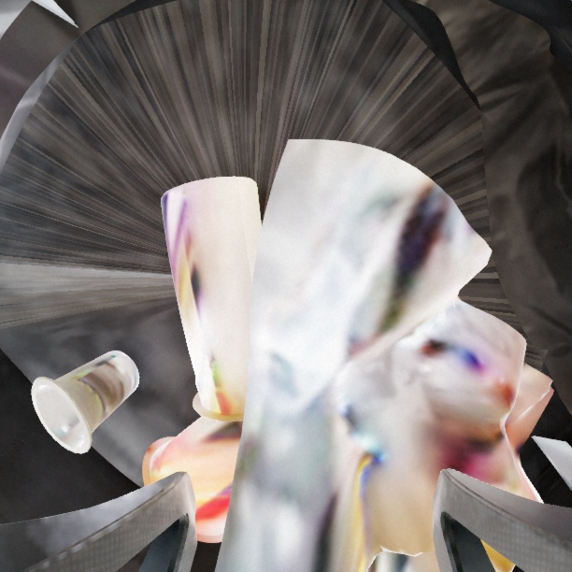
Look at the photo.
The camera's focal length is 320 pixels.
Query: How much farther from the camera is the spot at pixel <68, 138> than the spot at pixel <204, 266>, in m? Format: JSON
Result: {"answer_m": 0.044}
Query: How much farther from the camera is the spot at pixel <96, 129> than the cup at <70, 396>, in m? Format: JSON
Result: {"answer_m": 0.035}
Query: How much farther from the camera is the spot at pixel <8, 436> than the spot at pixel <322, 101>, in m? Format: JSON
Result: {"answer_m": 0.023}
